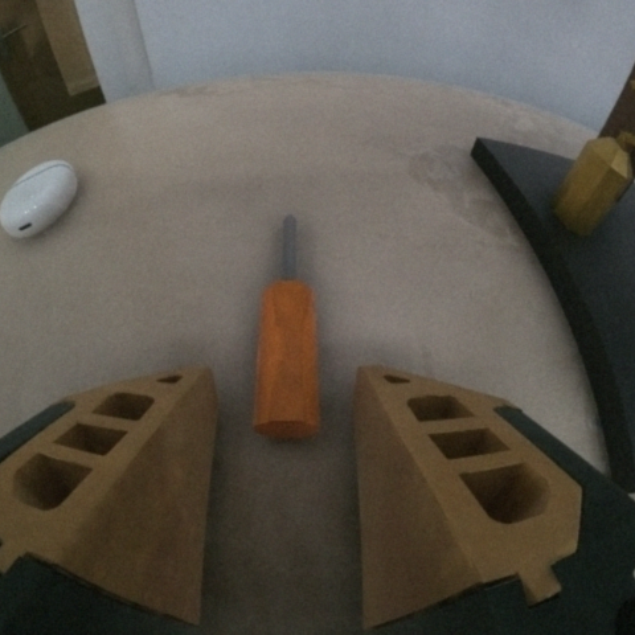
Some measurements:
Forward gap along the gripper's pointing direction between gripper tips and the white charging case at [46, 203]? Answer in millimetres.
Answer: About 66 millimeters
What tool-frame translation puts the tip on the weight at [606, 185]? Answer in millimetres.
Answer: Right 129 millimeters / up 62 millimeters / forward 34 millimeters
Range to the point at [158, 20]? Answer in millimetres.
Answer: About 203 millimeters
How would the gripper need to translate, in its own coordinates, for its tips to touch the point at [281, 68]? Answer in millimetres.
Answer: Left 13 millimeters / up 145 millimeters / forward 312 millimeters
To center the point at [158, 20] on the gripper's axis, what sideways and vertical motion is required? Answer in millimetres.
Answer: Left 136 millimeters / up 208 millimeters
